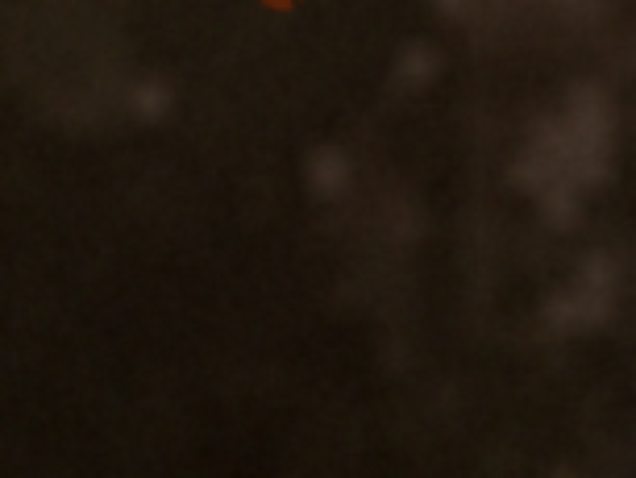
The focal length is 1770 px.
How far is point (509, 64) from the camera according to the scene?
21.6 centimetres

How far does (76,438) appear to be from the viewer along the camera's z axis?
17.7 cm

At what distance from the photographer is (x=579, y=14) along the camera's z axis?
0.22 meters

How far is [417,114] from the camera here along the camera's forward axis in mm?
212

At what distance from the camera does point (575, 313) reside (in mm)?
220

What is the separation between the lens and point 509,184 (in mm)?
218

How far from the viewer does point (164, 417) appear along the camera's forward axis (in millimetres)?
189

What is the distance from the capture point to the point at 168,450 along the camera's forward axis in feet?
0.62

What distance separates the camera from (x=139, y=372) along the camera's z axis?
187mm
